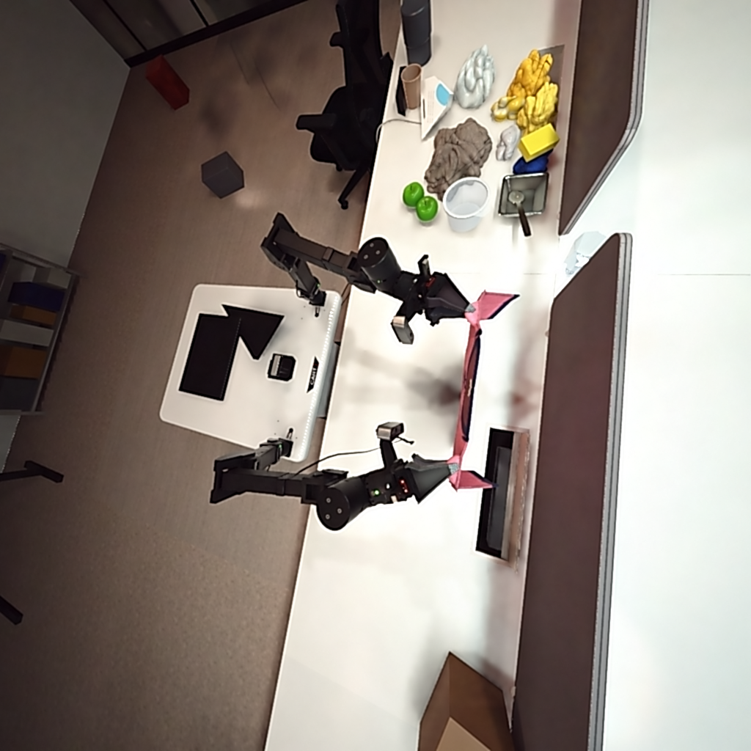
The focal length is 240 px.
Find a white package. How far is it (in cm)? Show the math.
Location: (433, 90)
Opposite edges: (420, 107), (450, 107)
Apparent size = 450 − 420 = 30 px
True size ≈ 11.4 cm
Distance = focal length × true size / apparent size = 240 × 11.4 / 30 = 91.2 cm
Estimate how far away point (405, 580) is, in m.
0.772
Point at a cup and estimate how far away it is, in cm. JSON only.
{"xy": [411, 76], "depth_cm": 96.9}
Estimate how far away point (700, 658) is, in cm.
57.3
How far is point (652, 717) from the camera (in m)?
0.581
